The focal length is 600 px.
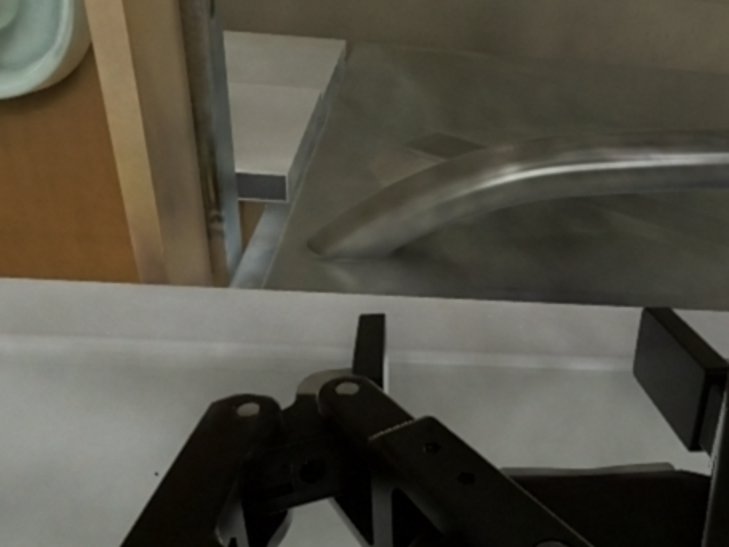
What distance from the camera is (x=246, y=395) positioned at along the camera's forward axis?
11.6 centimetres

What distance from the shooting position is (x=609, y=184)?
9.11 inches

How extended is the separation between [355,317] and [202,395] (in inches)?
2.12

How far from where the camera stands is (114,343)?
18.5 centimetres

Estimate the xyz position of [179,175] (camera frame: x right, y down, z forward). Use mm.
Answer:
(-76, -40, 271)

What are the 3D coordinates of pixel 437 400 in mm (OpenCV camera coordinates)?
(25, 42, 188)

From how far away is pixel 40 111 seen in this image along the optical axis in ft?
1.057

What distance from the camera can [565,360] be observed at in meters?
0.181

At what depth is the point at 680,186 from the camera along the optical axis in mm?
232

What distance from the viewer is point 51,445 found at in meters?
0.202

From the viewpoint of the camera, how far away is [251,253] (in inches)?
13.39

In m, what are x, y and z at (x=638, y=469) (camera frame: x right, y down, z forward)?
(0.046, 0.033, 0.092)

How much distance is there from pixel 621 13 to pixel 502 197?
846 mm

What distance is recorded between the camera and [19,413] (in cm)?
19.6
